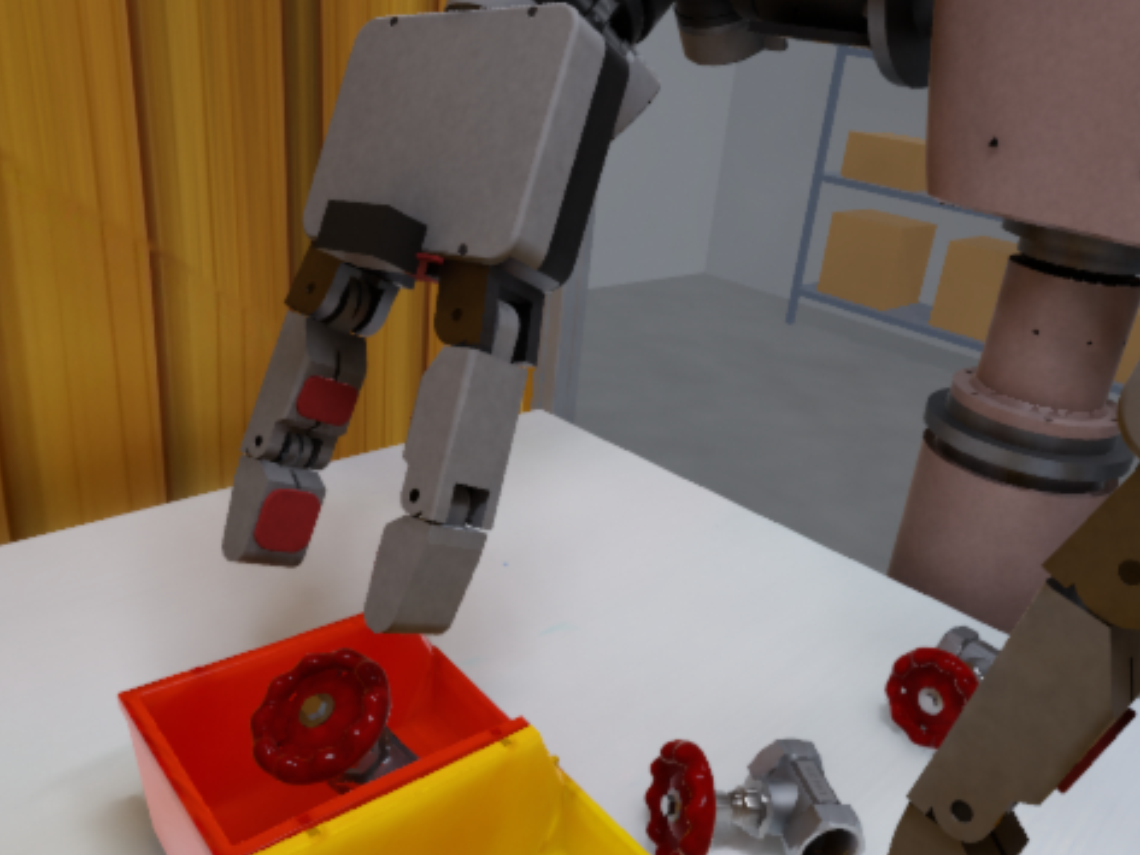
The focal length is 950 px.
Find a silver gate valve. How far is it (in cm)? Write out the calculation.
Position in the image: (835, 832)
Edge pixels: (648, 810), (852, 810)
Span in pixels = 852 - 648 = 204 px
Actual span ~ 10.2 cm
Distance = focal length * actual span / span in pixels = 950 * 10.2 / 204 = 47.5 cm
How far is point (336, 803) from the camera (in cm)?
37.5
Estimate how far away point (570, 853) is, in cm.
46.3
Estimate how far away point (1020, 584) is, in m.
0.755
